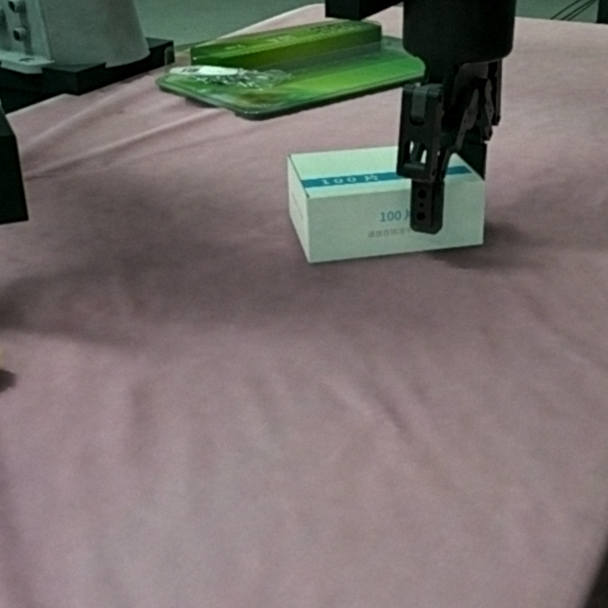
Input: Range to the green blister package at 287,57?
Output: Roughly 1177 mm.
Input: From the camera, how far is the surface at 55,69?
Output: Roughly 1135 mm.
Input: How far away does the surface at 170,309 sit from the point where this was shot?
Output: Roughly 669 mm.
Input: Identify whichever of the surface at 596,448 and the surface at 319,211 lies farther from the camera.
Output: The surface at 319,211.
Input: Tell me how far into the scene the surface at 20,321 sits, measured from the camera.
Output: Roughly 660 mm.
